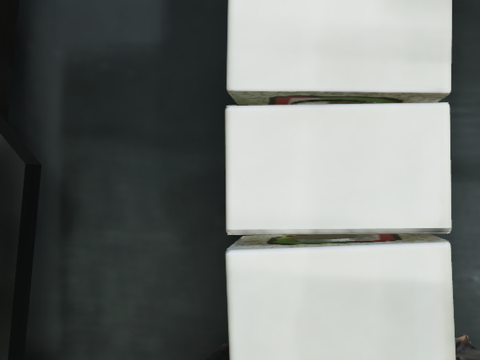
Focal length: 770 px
What would you say the width of the white sushi roll at (358,172) is?
(1) 0.4 in
(2) 0.8 in
=> (2)
Measure the white sushi roll at (358,172) for me, longest side.
(1) 1.4 in
(2) 0.9 in
=> (1)
